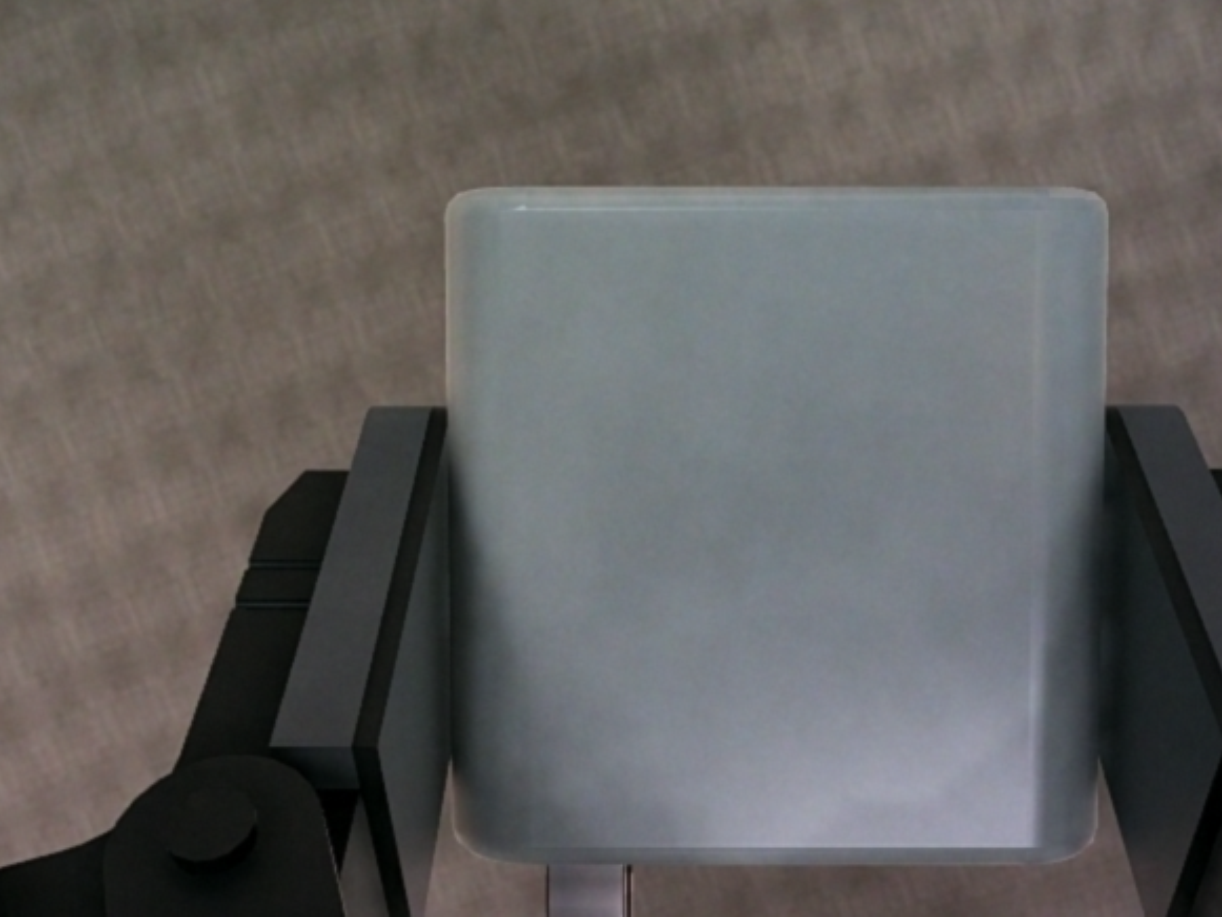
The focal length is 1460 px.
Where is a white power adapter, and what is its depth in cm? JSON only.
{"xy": [785, 421], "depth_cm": 10.8}
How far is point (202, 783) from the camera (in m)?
0.09
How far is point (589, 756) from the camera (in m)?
0.11
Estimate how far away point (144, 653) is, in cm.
18.4
